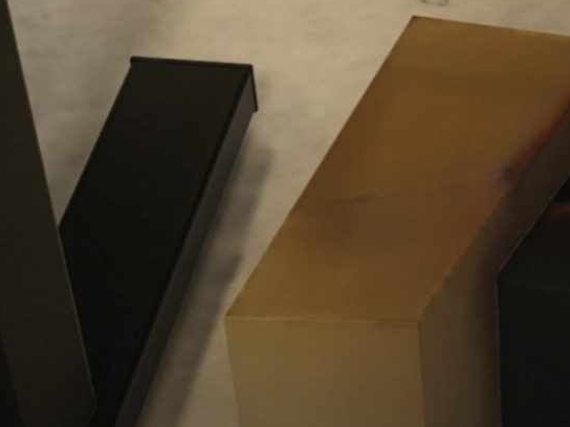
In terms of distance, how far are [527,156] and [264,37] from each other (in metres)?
0.336

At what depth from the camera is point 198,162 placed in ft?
3.515

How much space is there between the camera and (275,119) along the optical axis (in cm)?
115.9

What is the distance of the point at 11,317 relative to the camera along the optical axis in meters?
0.825

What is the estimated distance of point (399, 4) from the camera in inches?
48.32

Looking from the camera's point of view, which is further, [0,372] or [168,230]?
[168,230]

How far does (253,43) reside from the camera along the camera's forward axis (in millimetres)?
1212

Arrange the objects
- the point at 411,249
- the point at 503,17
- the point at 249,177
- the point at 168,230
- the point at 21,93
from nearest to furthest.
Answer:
1. the point at 21,93
2. the point at 411,249
3. the point at 168,230
4. the point at 249,177
5. the point at 503,17

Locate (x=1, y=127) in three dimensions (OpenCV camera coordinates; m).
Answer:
(-0.108, -0.033, 0.798)

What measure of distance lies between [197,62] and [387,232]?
0.281m

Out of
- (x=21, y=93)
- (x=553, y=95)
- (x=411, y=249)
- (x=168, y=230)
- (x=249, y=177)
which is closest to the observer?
(x=21, y=93)

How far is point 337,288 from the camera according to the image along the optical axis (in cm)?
86.0

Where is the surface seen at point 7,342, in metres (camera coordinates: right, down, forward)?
(-0.109, 0.051, 0.824)

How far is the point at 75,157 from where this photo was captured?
1.150 meters

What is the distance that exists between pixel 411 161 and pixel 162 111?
0.744 feet

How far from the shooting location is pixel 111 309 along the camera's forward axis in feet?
3.269

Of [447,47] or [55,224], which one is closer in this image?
[55,224]

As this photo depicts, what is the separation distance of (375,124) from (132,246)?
0.158 metres

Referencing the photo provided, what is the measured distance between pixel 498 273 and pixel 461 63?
0.123 metres

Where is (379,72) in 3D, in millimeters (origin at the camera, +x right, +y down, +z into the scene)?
(43, -65, 964)

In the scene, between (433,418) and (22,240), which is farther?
(433,418)

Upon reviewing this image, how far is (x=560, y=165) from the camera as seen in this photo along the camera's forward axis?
0.948m

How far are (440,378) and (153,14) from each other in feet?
1.403
